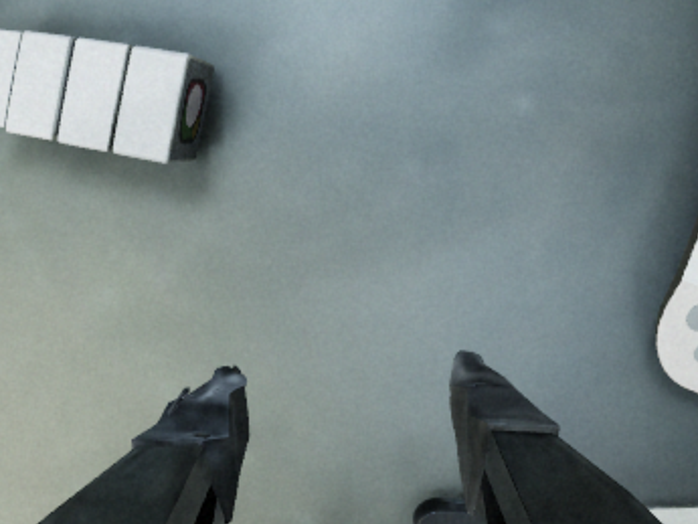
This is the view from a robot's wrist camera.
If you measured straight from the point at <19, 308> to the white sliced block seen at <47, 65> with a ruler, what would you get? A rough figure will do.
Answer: About 11 centimeters apart.
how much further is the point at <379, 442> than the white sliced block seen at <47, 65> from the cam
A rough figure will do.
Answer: Something like 6 centimeters.
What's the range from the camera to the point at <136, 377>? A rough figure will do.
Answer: It's 28 centimeters away.
